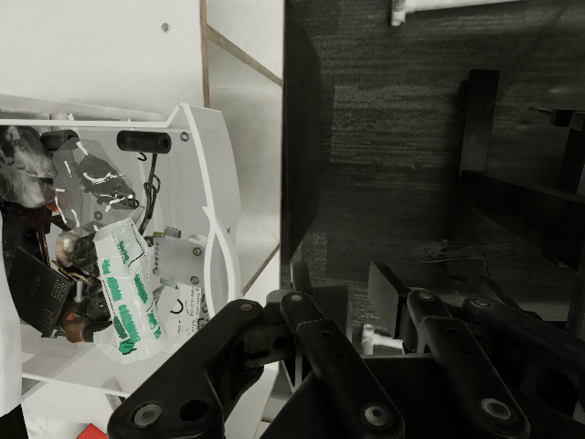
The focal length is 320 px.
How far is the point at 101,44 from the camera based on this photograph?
0.976 feet

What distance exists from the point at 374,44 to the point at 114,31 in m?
0.903

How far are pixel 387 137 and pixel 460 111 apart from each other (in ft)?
0.750

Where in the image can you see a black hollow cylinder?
(50,144)

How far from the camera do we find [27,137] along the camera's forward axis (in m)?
0.184

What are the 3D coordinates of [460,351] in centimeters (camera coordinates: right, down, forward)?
(4.4, 3.5, 8.3)

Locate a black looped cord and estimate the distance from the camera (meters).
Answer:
(150, 201), 0.192 meters

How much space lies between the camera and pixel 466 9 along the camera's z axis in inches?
36.54

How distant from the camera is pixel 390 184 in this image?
42.75 inches

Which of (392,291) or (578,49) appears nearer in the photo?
(392,291)

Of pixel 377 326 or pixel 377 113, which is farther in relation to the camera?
pixel 377 326

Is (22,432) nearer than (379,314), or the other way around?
(379,314)

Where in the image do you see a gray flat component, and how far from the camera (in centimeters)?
(166,251), 18.4 centimeters

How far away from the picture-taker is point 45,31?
0.306 m

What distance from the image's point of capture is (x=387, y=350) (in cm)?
123.3

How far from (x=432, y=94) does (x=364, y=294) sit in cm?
72.5

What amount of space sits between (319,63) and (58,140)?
956 millimetres

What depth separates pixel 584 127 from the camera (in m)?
0.311

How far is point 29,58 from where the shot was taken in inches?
12.43

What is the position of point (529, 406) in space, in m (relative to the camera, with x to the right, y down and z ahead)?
(0.055, 0.044, 0.074)
